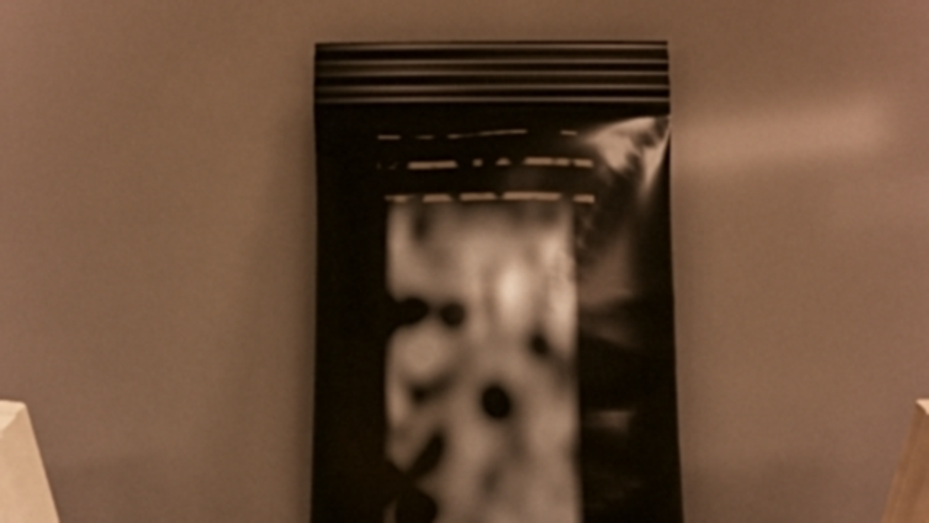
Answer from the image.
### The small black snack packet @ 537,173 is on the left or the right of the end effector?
right

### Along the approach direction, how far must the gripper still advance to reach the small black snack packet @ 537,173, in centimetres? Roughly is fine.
3

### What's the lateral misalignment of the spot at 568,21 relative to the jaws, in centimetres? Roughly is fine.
2 right

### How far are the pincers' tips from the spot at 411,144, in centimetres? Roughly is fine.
5

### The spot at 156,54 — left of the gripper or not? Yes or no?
yes

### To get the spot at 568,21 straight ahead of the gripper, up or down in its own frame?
up

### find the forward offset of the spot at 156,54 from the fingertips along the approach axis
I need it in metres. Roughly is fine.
0.06

